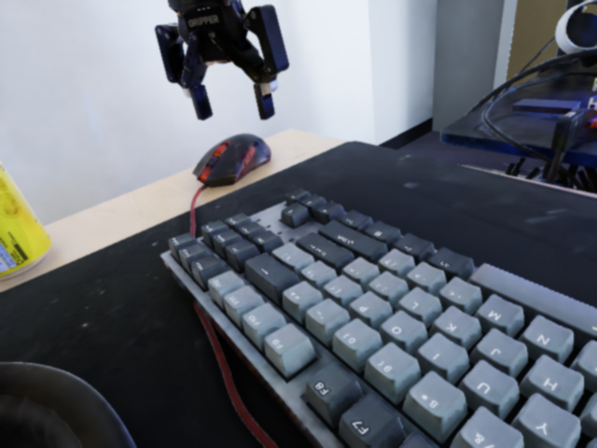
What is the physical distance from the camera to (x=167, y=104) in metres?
0.743

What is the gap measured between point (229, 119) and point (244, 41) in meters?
0.503

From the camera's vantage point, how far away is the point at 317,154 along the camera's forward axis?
0.447m

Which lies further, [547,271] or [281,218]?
[281,218]

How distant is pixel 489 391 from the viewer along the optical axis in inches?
4.88

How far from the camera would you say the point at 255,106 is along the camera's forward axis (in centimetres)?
87.3

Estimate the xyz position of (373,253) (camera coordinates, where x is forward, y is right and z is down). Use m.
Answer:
(0.204, 0.044, 0.017)

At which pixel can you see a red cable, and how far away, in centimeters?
(214,342), 19.7 centimeters

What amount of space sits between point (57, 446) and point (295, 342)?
0.320ft

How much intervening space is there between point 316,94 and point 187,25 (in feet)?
2.170

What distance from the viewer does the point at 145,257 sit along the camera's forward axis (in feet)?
0.974

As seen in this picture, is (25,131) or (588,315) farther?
(25,131)

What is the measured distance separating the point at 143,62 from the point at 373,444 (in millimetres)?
774

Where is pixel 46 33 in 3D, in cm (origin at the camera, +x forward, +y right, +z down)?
(58.8, -42.7, -32.3)

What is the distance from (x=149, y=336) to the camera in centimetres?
21.8

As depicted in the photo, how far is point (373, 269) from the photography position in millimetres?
192

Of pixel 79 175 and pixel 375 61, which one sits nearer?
pixel 79 175

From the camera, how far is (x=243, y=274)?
214 mm
